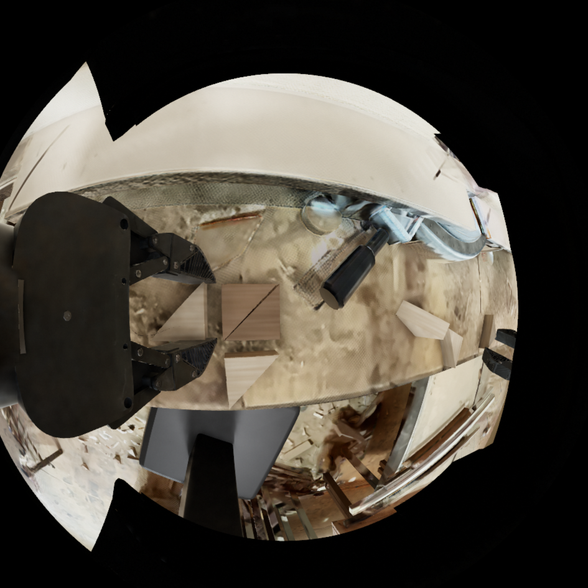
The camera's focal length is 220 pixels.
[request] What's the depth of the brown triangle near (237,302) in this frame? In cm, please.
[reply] Maybe 18.7 centimetres.
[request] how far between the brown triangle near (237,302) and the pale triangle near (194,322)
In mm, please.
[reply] Roughly 41 millimetres in a straight line.
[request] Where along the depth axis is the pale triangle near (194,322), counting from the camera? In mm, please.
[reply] Roughly 168 millimetres from the viewpoint.
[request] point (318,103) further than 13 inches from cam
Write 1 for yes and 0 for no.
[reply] 0
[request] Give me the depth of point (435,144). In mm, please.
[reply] Close to 214 millimetres.
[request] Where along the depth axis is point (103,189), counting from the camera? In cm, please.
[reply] That's 11.5 centimetres.
